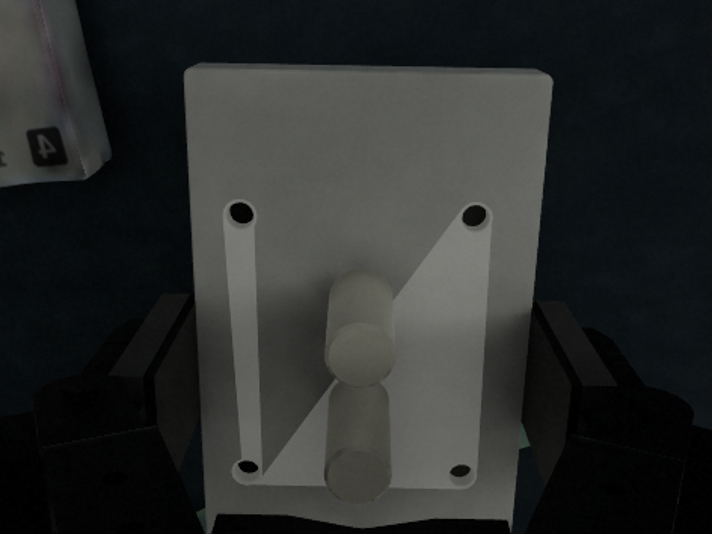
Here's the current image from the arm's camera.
- Quick one: depth of the white rectangular plate at 421,306?
- approximately 5.7 inches
- Which is at less depth: the point at 104,153 or the point at 604,477?
- the point at 604,477
- Depth to the point at 122,346, please.
- approximately 5.4 inches
- Work out whether the point at 448,365 or the point at 46,124 is the more distant one.
- the point at 46,124
- Is it the point at 634,319 or the point at 156,474 that's farther from the camera?
- the point at 634,319
